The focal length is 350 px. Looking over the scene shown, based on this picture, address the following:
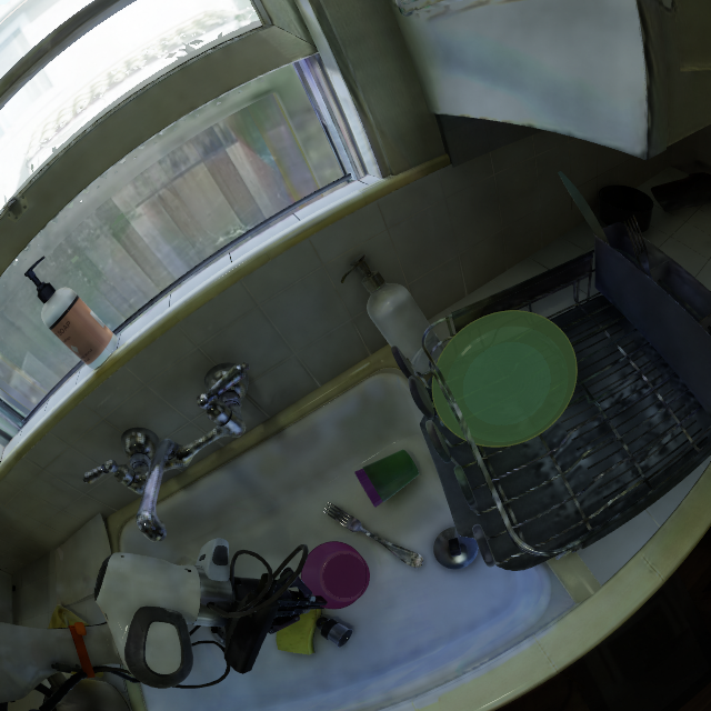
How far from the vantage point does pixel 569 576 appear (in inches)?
11.58

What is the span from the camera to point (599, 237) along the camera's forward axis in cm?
39.5

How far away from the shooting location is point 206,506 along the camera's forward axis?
0.629 metres

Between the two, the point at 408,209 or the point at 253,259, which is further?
the point at 408,209

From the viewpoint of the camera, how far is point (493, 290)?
61.6cm

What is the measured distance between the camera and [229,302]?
0.452m

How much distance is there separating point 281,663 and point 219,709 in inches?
7.57

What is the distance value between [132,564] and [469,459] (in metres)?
0.447

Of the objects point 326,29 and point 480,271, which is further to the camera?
point 480,271

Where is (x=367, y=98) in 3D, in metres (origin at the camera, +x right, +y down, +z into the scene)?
(0.015, -0.325, 0.357)

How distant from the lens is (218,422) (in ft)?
1.405

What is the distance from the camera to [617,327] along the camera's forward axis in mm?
453

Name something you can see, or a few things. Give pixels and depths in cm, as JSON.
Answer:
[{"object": "soap bottle", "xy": [67, 323], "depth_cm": 36.5}, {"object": "small cylinder", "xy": [333, 633], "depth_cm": 45.1}, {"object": "green plate", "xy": [490, 400], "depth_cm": 41.0}]

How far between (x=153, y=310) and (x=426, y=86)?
49.6 centimetres

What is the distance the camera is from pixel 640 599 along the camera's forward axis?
22.5 cm

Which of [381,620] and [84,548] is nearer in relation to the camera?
[381,620]

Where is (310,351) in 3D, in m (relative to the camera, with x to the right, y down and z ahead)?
(-0.073, -0.006, 0.562)

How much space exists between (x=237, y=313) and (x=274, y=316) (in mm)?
56
